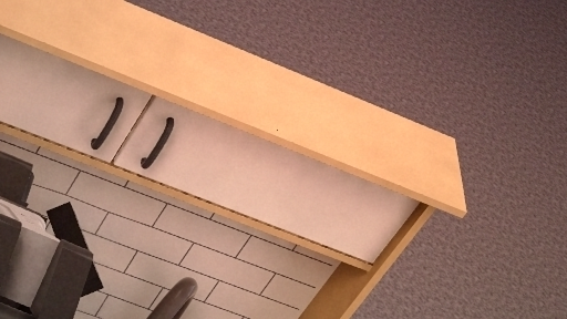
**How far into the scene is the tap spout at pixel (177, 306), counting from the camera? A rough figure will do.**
About 6 feet.

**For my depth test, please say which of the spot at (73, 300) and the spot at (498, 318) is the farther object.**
The spot at (498, 318) lies farther out.

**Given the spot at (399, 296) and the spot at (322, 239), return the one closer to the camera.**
The spot at (322, 239) is the nearer one.

